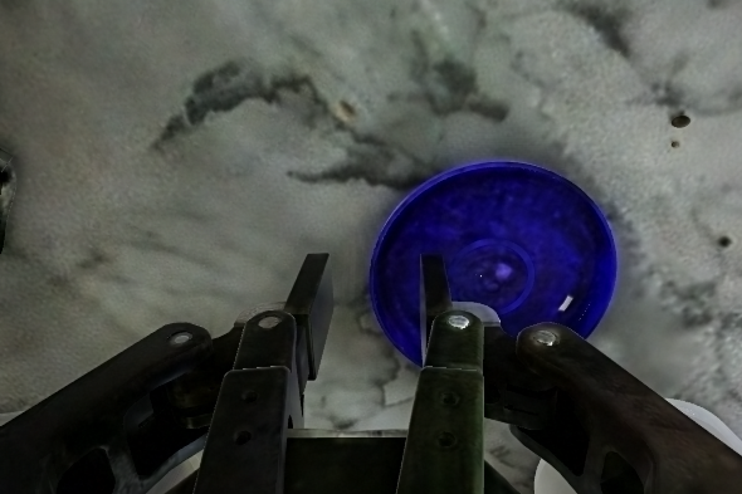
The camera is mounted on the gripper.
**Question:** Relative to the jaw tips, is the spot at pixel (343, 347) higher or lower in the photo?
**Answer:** lower

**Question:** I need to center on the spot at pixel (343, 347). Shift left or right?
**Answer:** left

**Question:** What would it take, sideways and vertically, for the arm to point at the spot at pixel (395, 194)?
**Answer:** right: 0.7 cm and up: 2.3 cm

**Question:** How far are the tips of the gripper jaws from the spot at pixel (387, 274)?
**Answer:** 1.7 cm

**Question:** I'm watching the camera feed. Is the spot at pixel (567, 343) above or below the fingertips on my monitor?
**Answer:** below

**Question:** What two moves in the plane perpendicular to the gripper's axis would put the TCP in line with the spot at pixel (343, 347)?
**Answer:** left: 1.4 cm and down: 3.9 cm

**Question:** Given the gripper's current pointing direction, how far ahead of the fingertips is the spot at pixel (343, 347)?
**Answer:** 1.7 cm

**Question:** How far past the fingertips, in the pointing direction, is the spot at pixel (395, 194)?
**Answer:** 1.9 cm

